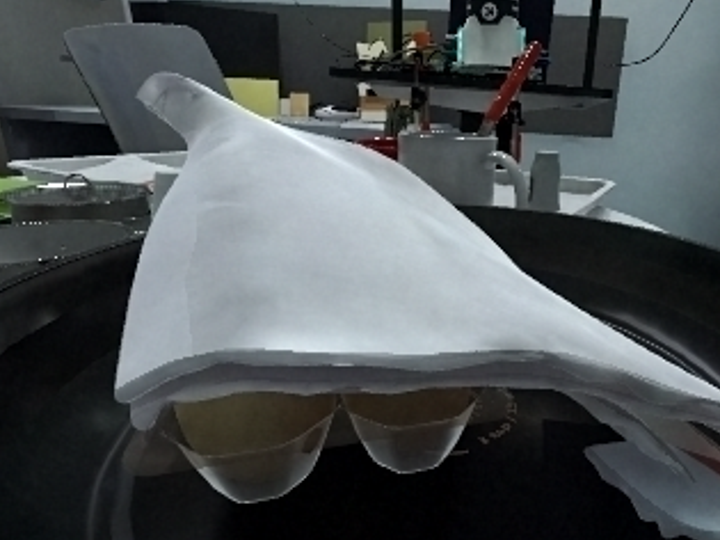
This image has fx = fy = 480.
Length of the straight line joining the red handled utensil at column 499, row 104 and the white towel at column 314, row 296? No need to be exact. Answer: The actual distance between the red handled utensil at column 499, row 104 and the white towel at column 314, row 296 is close to 0.37 meters.
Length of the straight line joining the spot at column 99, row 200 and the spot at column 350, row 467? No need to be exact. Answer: The actual distance between the spot at column 99, row 200 and the spot at column 350, row 467 is close to 0.36 meters.
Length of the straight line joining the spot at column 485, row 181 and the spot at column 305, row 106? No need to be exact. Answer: The actual distance between the spot at column 485, row 181 and the spot at column 305, row 106 is close to 2.09 meters.
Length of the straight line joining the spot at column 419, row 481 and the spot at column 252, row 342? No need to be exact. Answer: The actual distance between the spot at column 419, row 481 and the spot at column 252, row 342 is close to 0.11 meters.
